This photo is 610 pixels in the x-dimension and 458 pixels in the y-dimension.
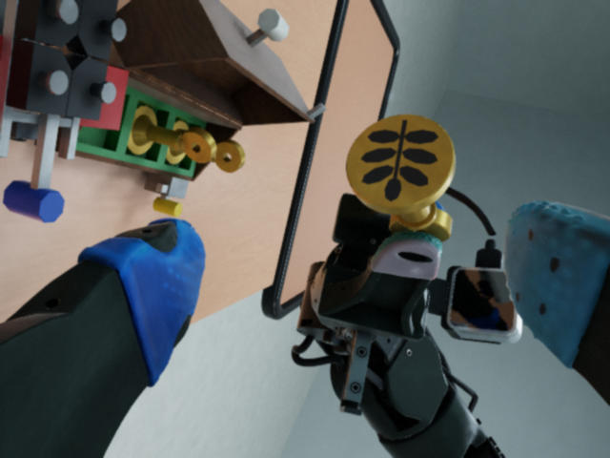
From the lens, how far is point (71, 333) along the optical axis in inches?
3.15

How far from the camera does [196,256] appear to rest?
11.3cm

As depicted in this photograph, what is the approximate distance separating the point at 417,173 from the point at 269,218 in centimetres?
59.5

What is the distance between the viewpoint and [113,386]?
0.09 metres

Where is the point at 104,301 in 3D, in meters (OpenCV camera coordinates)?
(-0.032, 0.012, 0.087)

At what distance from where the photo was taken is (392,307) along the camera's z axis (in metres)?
0.30

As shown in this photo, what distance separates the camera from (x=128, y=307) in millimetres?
93

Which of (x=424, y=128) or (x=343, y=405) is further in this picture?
(x=343, y=405)

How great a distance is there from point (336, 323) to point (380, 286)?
0.307 feet

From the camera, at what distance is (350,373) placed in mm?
302

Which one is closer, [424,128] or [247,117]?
[424,128]

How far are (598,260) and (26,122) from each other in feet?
0.84

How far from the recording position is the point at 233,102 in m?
0.50

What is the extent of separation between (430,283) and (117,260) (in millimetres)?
281

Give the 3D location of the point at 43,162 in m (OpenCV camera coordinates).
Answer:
(-0.130, -0.033, 0.267)

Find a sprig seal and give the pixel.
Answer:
(386, 171)

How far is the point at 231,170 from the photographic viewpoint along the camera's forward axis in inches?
18.44

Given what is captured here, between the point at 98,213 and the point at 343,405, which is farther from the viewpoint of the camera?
the point at 98,213
